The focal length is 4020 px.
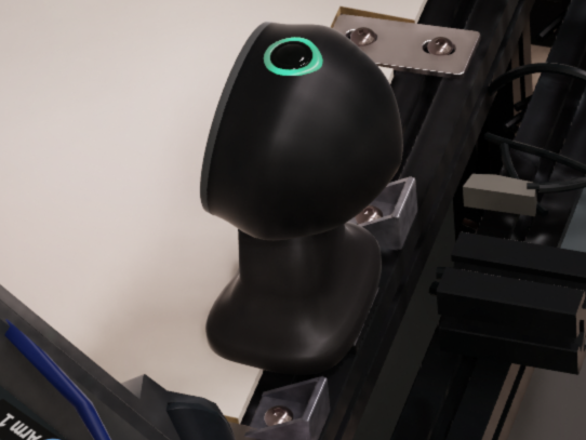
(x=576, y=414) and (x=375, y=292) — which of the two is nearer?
(x=375, y=292)

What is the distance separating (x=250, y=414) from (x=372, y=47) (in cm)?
25.0

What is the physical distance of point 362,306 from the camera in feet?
6.049

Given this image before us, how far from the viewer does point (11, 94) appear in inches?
78.12

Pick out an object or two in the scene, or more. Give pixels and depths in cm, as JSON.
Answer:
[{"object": "black rounded scanner", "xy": [303, 176], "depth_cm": 174.4}]

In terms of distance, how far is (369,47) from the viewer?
6.536 ft

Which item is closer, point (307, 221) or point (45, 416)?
point (45, 416)

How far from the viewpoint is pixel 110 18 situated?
79.53 inches

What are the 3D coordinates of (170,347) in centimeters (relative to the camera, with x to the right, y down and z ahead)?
(-5.6, 5.9, 185.0)

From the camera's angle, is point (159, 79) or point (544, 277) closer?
point (544, 277)

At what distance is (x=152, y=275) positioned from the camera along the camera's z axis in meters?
1.885

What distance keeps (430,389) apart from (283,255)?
0.092 meters

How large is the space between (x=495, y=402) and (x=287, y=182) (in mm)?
155

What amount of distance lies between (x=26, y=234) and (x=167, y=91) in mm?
116

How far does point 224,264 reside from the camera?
1.887 meters

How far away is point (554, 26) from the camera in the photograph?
2.079 meters

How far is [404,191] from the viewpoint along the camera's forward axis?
1889mm

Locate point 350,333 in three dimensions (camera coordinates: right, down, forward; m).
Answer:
(0.026, 0.052, 1.834)
